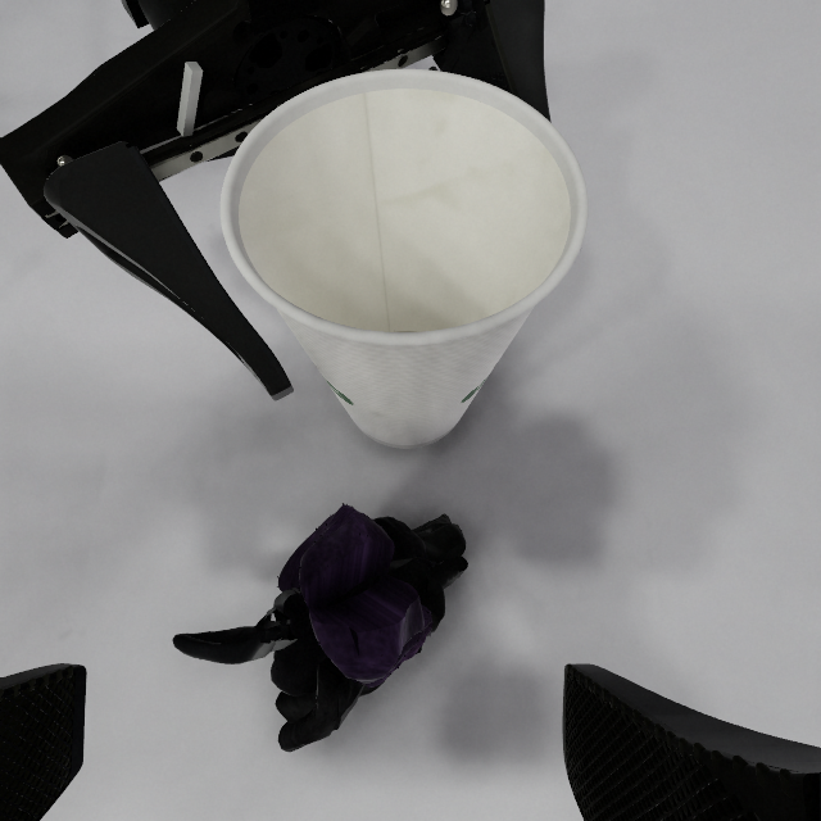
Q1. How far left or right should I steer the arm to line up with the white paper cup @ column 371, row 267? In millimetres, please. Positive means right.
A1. 3

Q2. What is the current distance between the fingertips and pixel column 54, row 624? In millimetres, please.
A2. 145

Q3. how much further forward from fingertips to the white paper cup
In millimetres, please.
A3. 75

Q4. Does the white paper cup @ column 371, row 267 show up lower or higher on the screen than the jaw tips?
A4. higher

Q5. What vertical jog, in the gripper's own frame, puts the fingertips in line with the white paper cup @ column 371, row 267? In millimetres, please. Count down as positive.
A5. -127

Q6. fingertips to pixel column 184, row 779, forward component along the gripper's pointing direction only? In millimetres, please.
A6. 70

